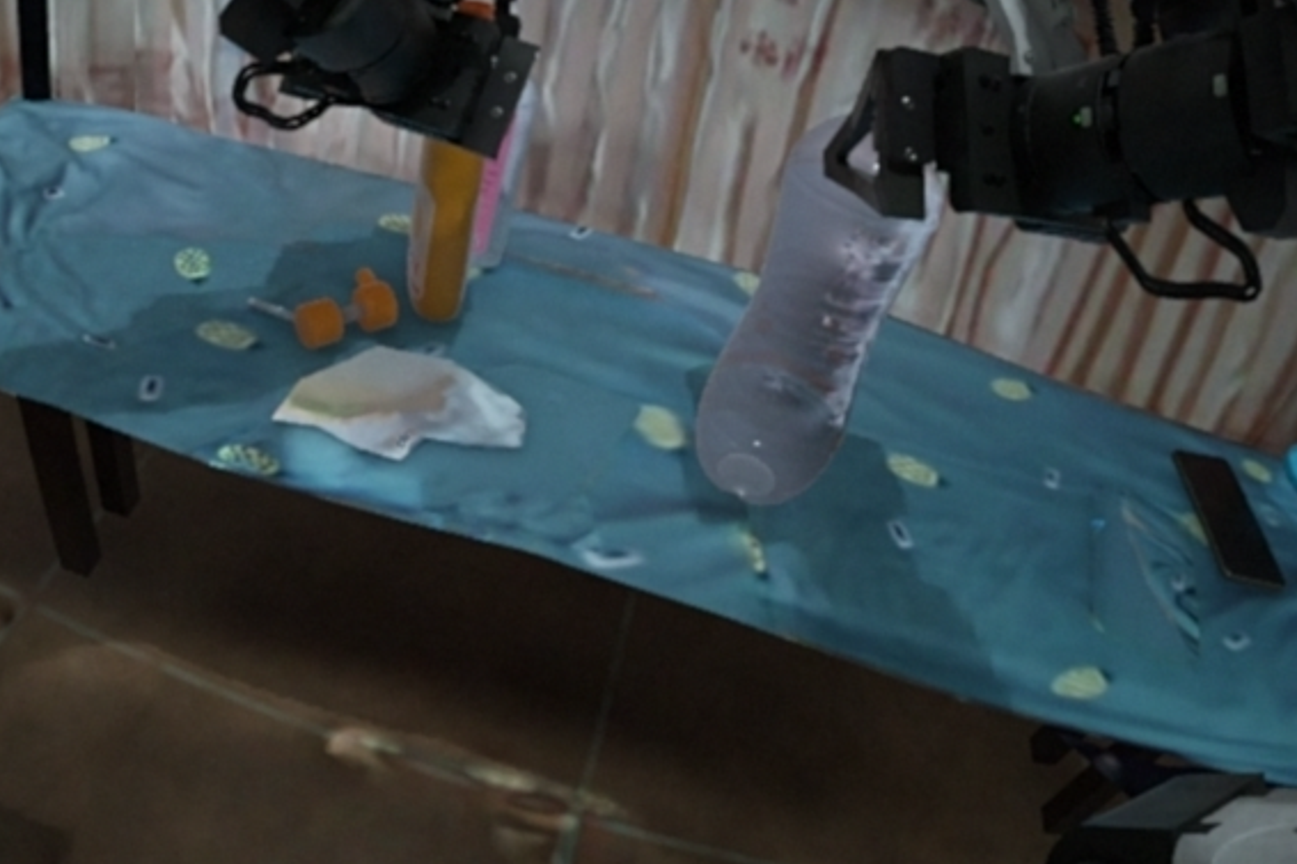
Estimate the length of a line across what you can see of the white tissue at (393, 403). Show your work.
Actual size ≈ 14.7 cm
Opposite edges: (298, 384), (524, 429)
Apparent size = √((524 - 298)² + (429 - 384)²) = 230 px
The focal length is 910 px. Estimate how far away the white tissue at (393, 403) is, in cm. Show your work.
Distance from the camera = focal length × actual size / apparent size = 910 × 14.7 / 230 = 58.2 cm
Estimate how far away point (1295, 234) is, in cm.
21.7
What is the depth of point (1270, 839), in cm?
18.8
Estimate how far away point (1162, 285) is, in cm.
26.0
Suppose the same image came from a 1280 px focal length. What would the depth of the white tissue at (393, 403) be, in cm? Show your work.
Distance from the camera = focal length × actual size / apparent size = 1280 × 14.7 / 230 = 81.8 cm
